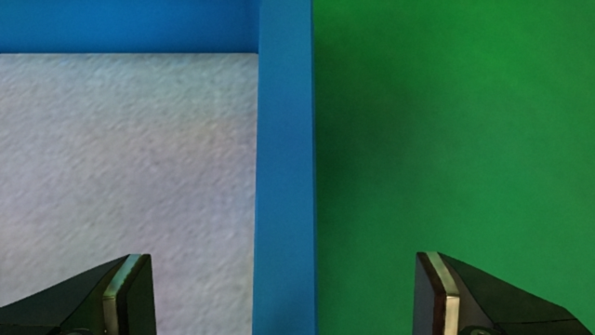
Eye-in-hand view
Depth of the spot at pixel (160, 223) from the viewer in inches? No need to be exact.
12 inches
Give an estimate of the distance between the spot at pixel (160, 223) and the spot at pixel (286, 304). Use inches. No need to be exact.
5 inches
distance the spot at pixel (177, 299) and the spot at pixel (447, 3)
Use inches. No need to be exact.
9 inches
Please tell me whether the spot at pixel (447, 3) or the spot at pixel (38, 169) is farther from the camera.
the spot at pixel (447, 3)
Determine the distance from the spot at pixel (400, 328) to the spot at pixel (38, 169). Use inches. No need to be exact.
8 inches
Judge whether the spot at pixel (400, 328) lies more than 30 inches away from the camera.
no
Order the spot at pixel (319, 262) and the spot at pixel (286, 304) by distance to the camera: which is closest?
the spot at pixel (286, 304)
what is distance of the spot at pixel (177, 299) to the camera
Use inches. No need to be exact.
11 inches
